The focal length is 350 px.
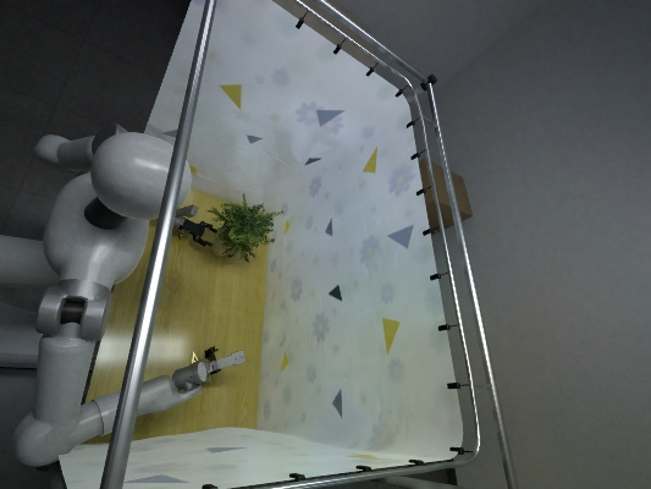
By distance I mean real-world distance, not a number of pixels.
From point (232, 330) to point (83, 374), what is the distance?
2.310 ft

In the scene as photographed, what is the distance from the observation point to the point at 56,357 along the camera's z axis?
2.318 ft

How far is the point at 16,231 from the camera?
1716 mm

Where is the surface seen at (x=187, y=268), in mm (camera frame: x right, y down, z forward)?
(-574, 99, 1423)

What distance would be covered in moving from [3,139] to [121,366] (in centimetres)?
156.1

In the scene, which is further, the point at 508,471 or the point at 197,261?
the point at 197,261

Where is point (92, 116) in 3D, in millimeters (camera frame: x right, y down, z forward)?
(-1473, -802, 2155)

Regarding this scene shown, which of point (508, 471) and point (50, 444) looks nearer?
point (508, 471)

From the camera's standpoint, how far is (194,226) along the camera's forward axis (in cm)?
140.7

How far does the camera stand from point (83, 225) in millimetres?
768

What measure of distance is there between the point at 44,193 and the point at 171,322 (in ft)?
4.001

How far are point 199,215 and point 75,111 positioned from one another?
1318 mm

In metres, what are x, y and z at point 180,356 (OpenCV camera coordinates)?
(-0.547, 0.418, 1.287)

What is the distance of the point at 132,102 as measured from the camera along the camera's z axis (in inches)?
92.86

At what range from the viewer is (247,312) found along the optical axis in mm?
1513

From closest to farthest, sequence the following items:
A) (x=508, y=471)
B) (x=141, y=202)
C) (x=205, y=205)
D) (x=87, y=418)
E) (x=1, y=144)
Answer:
(x=141, y=202), (x=508, y=471), (x=87, y=418), (x=205, y=205), (x=1, y=144)

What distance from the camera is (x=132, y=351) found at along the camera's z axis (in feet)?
1.235

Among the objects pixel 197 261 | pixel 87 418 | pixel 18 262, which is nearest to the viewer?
pixel 87 418

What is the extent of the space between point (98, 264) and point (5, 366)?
3.778 ft

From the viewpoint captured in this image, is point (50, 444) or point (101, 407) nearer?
point (50, 444)

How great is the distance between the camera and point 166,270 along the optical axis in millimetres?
1369

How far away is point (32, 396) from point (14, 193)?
1.018m

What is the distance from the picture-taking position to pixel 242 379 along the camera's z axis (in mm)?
1396
